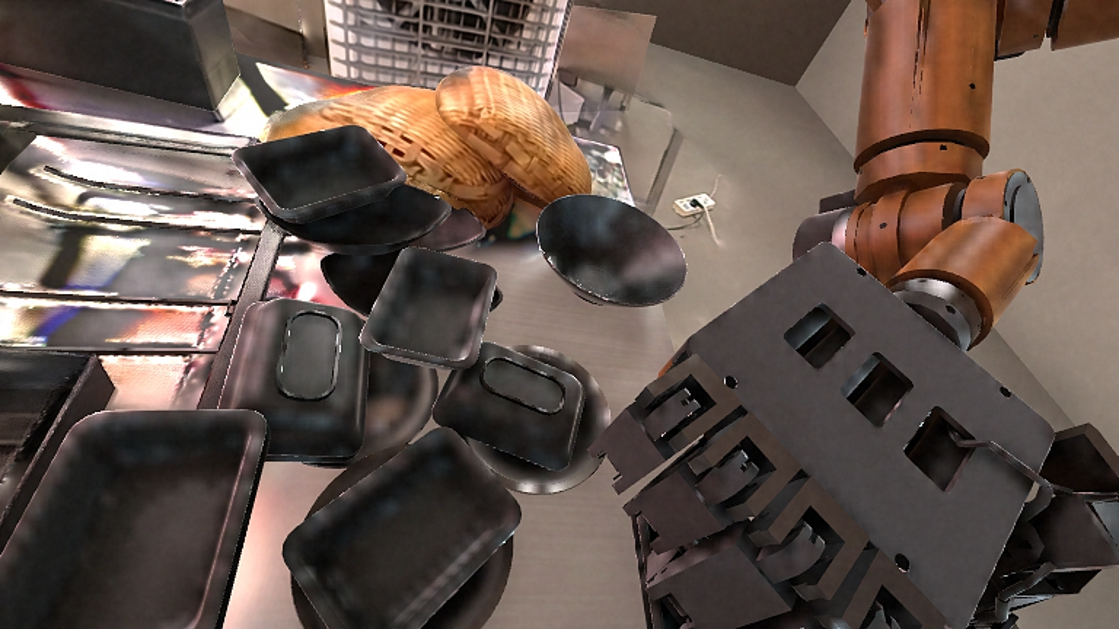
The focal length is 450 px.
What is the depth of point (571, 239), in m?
0.423
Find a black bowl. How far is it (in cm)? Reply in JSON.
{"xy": [612, 271], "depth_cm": 43.2}
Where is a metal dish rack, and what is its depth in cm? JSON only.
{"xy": [252, 291], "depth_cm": 28.0}
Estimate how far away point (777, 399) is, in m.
0.176
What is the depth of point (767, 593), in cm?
15.4
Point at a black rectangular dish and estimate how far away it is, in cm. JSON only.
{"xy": [315, 398], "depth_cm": 22.5}
